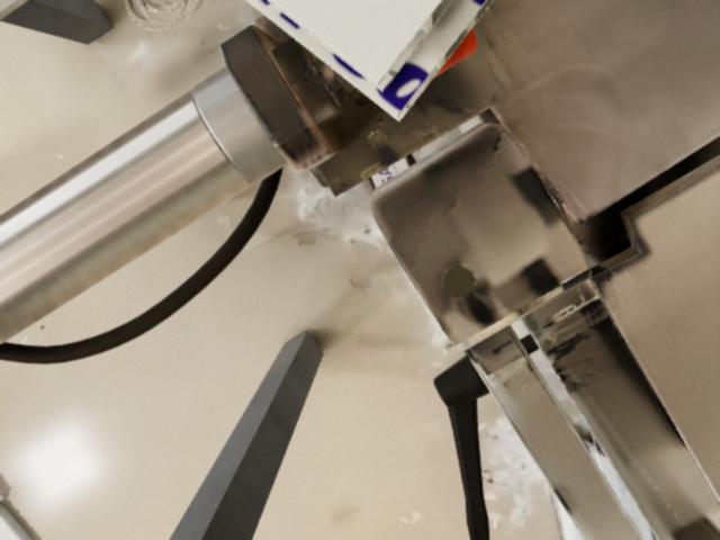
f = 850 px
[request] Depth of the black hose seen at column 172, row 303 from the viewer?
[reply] Maybe 29.2 centimeters.
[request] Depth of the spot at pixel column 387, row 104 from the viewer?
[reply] Maybe 20.7 centimeters.
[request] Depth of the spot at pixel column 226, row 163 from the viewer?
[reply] Maybe 23.8 centimeters.
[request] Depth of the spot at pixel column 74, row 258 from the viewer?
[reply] Maybe 24.4 centimeters.
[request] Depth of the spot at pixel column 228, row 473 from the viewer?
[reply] Maybe 72.8 centimeters.
